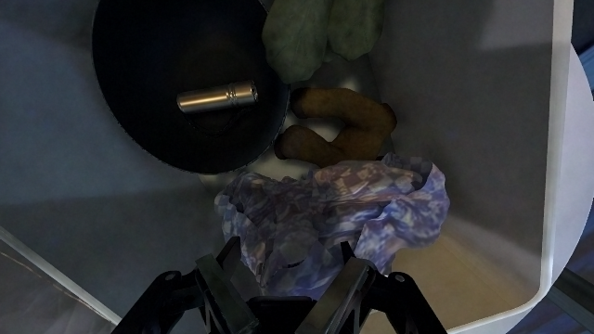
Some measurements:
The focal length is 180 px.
<question>Depth check: is the surface at (592, 49) in front of the brown soft toy at (367, 115) from the camera's point of view?</question>
<answer>nope</answer>
<question>Depth check: is the surface at (111, 97) in front of the surface at (512, 199) from the camera's point of view?</question>
<answer>nope</answer>
<question>Depth check: is the small torch at (198, 99) in front of the surface at (495, 158) from the camera's point of view?</question>
<answer>nope</answer>
<question>Depth check: is the surface at (488, 191) in front of the surface at (368, 122) from the camera's point of view?</question>
<answer>yep</answer>
<question>How much distance lies between the brown soft toy at (367, 115) and the small torch at (198, 99), point to point?</question>
<answer>0.18 metres</answer>
<question>Say how far the surface at (495, 158) is from the surface at (247, 37).</question>
<answer>0.24 metres</answer>
<question>Tell me the distance from the camera to the surface at (247, 37).</question>
<answer>0.20 metres</answer>
